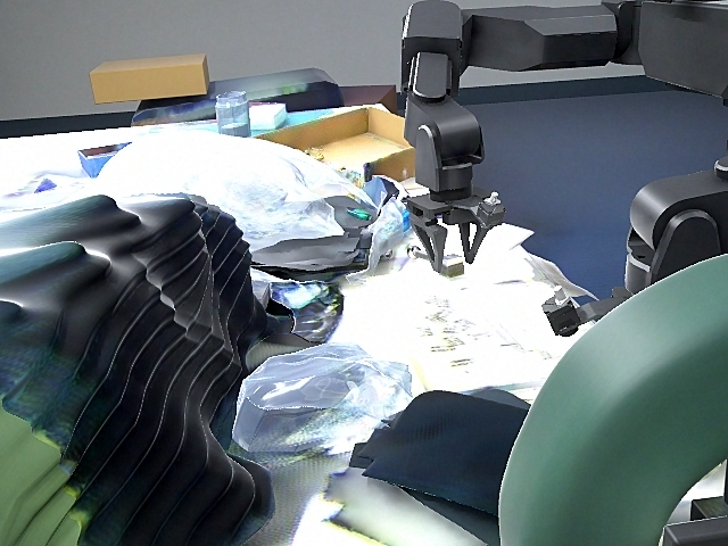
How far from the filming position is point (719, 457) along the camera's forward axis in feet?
1.25

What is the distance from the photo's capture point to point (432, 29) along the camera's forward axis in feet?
3.64

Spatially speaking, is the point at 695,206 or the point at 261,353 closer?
the point at 695,206

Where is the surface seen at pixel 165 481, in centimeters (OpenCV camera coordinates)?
(-15.1, 15.9, 58.3)

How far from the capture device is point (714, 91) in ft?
3.33

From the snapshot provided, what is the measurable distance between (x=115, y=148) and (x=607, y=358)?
166.3 centimetres

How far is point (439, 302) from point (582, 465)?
60.3 cm

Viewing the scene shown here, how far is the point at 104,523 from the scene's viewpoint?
1.732 feet

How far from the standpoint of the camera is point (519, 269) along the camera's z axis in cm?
106.1

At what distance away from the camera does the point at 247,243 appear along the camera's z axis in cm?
100.8

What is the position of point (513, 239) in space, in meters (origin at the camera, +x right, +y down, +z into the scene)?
(0.233, -0.052, 1.190)

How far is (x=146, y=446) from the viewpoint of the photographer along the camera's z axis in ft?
1.89

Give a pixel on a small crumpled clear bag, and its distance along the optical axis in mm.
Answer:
[278, 393], 736 mm

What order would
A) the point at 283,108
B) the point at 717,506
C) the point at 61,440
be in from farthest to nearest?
the point at 283,108, the point at 61,440, the point at 717,506

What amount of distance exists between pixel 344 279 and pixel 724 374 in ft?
2.49

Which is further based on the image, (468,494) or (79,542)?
(468,494)

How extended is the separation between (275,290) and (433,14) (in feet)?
1.64

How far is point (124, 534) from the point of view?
537mm
